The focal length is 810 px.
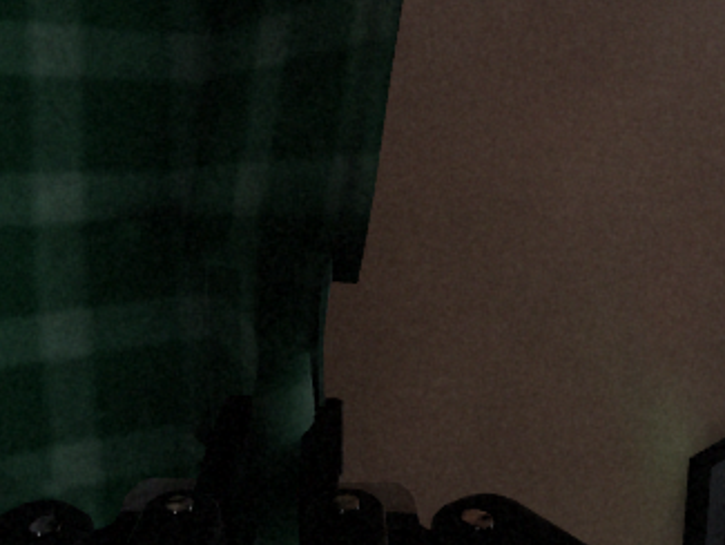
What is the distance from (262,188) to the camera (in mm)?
206

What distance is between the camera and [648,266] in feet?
1.434

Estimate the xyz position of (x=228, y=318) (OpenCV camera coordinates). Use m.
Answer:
(-0.038, 0.012, 0.225)

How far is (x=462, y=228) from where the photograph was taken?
34.2 centimetres

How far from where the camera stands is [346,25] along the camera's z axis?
0.189 meters

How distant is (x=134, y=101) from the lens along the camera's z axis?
0.227 m

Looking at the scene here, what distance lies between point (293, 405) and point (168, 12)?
131 millimetres

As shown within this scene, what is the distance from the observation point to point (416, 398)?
13.57 inches

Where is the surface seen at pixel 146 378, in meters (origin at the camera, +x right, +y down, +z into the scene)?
(-0.065, 0.031, 0.242)

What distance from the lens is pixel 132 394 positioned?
9.51 inches

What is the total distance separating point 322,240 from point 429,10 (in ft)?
0.525

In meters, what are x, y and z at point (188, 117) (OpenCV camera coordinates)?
(-0.052, -0.047, 0.237)

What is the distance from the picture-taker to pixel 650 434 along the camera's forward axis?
471mm

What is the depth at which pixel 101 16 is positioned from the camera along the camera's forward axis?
218 millimetres
